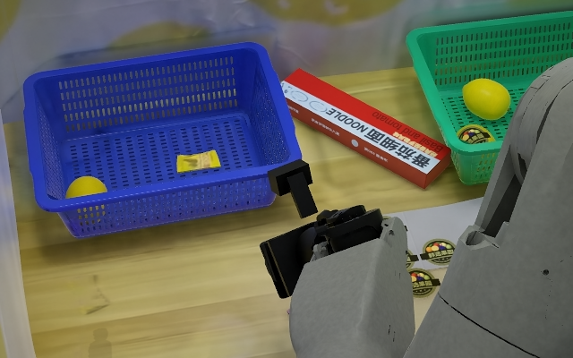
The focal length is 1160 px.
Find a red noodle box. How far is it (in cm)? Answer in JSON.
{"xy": [397, 147], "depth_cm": 164.4}
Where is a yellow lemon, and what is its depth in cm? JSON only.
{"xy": [494, 94], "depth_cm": 169.0}
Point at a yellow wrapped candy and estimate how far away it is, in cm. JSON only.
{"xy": [194, 165], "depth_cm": 164.2}
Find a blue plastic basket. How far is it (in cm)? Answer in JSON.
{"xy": [125, 165], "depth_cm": 164.8}
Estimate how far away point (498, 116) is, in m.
1.704
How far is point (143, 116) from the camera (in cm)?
169.1
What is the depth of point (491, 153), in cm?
157.1
